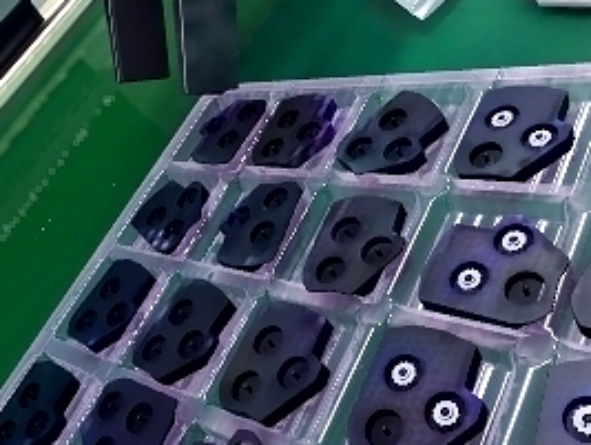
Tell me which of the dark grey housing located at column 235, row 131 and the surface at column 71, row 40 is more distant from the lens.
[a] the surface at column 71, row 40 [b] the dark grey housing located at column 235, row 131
a
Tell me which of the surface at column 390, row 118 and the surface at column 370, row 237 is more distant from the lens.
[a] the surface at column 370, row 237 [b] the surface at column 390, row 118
b
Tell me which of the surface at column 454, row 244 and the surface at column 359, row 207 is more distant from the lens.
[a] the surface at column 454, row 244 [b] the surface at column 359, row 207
b
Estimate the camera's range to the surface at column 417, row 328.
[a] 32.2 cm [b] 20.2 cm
b
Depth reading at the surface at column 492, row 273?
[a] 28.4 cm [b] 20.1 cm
b
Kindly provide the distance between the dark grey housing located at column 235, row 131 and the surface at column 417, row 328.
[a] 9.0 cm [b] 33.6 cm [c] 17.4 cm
c
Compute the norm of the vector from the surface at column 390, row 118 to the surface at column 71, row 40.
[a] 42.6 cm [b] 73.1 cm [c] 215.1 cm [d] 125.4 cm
a
